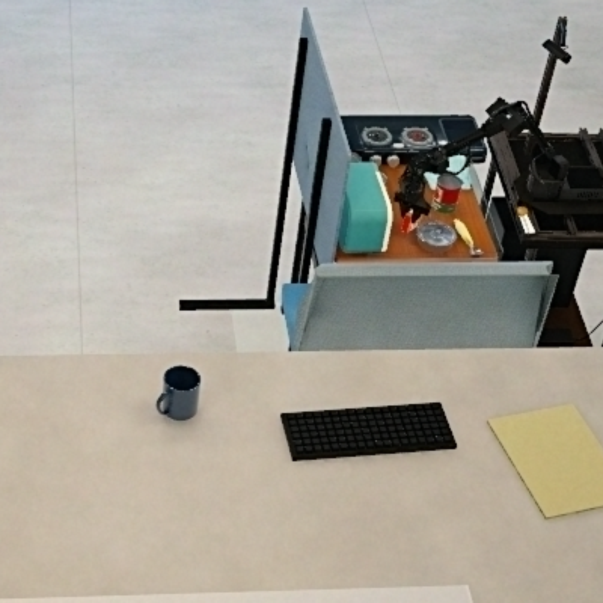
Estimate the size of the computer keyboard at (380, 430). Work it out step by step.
Physical size: about 35.5 cm
Opposite edges: (286, 437), (448, 425)
Size in pixels = sqrt((448 - 286)^2 + (437 - 425)^2) = 162 px
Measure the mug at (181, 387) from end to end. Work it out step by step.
Physical size: about 11.9 cm
Opposite edges: (173, 420), (187, 366)
Size in pixels = sqrt((187 - 173)^2 + (420 - 366)^2) = 56 px
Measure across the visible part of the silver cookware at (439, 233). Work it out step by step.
Physical size: about 9.8 cm
Opposite edges: (417, 229), (456, 237)
Size in pixels = sqrt((456 - 417)^2 + (237 - 229)^2) = 40 px
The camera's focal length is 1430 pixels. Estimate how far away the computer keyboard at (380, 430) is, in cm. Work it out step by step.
Depth = focal length * physical size / size in pixels = 1430 * 35.5 / 162 = 313.4 cm
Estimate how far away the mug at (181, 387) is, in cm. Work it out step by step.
Depth = focal length * physical size / size in pixels = 1430 * 11.9 / 56 = 303.9 cm
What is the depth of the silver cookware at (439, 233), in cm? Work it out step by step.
Depth = focal length * physical size / size in pixels = 1430 * 9.8 / 40 = 350.4 cm
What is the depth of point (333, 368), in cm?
320.7
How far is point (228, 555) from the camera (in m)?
2.800
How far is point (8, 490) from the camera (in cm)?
288.9
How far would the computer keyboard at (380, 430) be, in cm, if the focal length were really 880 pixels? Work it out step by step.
Depth = focal length * physical size / size in pixels = 880 * 35.5 / 162 = 192.8 cm
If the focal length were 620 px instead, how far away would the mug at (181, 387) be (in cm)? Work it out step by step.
Depth = focal length * physical size / size in pixels = 620 * 11.9 / 56 = 131.8 cm
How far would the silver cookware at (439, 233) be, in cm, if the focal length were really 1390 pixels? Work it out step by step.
Depth = focal length * physical size / size in pixels = 1390 * 9.8 / 40 = 340.6 cm
